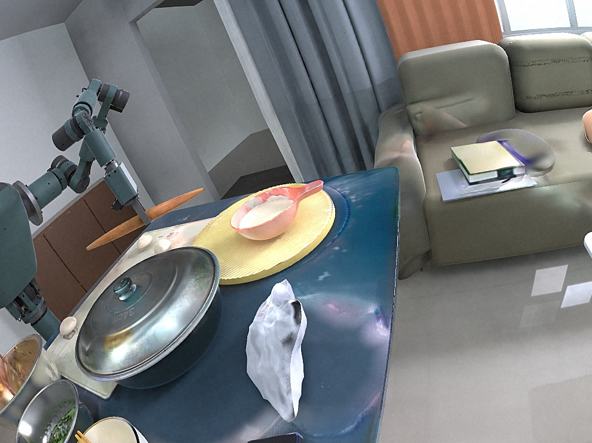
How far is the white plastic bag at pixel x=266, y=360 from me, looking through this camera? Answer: Roughly 15.1 inches.
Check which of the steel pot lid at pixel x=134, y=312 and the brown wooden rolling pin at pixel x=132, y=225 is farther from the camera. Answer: Looks like the brown wooden rolling pin.
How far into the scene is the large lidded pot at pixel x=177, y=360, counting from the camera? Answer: About 16.9 inches from the camera.
